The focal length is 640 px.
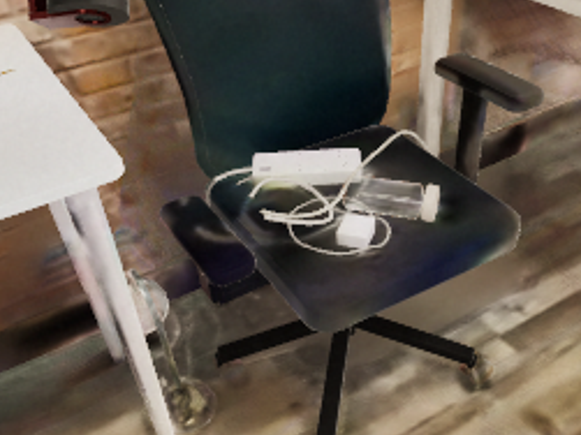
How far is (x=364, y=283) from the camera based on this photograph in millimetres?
1045

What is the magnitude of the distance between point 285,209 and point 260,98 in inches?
10.05

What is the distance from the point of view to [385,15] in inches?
53.17

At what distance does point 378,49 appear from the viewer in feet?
4.530

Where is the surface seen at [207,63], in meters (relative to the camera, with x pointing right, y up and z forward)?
(-0.152, 0.287, 1.258)

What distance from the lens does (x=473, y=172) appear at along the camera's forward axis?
135.6 cm

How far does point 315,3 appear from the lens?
1321 millimetres

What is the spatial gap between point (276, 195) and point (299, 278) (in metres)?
0.256

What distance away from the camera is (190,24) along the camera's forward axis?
122.9 cm

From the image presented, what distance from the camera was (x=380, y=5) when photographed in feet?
4.422

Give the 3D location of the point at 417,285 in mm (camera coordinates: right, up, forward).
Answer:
(222, -118, 1085)

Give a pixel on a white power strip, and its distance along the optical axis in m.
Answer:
(341, 165), 1.292 m

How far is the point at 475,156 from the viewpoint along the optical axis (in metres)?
1.334

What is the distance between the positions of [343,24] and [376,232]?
18.23 inches
